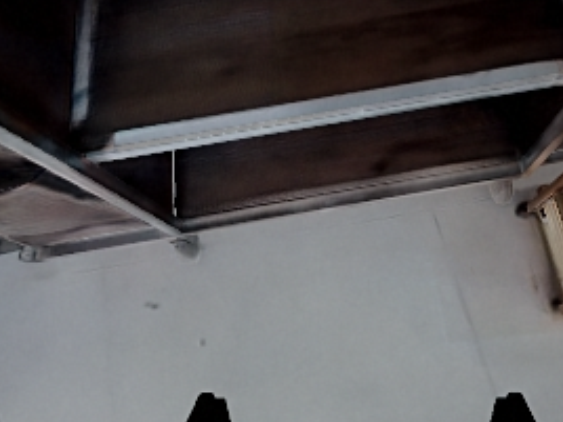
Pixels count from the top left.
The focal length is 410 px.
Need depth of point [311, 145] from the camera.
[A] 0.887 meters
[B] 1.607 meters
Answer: A
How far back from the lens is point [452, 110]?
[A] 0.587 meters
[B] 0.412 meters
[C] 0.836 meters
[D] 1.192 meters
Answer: C
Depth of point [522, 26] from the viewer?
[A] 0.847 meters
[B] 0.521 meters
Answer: B
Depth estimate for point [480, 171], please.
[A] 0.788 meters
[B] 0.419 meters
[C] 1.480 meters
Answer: A
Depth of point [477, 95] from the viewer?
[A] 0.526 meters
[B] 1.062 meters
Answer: A
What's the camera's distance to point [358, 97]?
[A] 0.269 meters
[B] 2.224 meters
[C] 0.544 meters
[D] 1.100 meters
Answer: C
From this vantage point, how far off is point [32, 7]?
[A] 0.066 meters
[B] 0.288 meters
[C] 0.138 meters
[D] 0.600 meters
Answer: D
